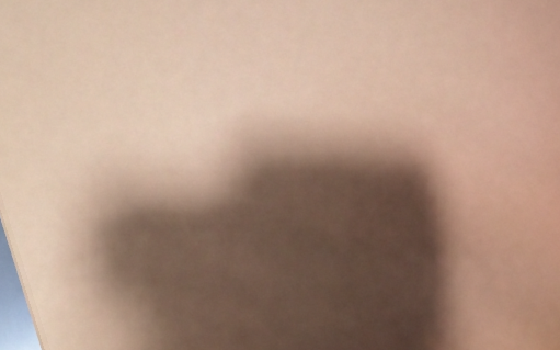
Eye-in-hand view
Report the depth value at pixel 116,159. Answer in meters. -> around 0.120 m
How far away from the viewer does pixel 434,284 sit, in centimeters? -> around 11.2 cm
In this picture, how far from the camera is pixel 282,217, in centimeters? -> around 11.6 cm
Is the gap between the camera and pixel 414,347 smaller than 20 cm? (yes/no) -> yes
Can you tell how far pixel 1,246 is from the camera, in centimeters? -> around 32.2 cm
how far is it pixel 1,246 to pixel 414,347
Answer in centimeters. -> around 28.4 cm
